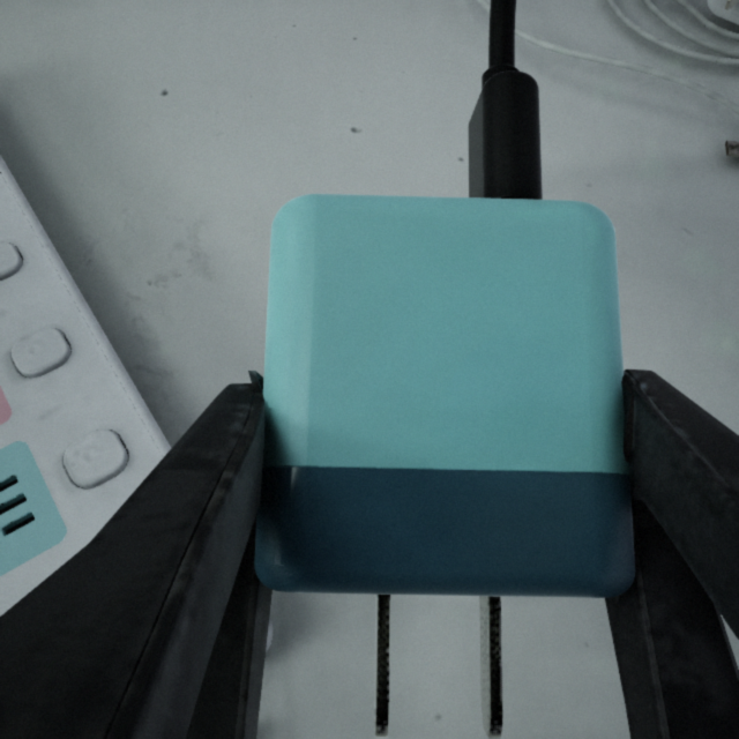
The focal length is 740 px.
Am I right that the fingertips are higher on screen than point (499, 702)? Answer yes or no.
Yes.

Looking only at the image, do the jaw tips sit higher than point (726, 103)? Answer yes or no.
No.

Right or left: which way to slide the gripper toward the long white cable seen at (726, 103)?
Right.

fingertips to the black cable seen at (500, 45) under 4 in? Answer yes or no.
Yes.

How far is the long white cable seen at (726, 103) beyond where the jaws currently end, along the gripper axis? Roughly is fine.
9 in.

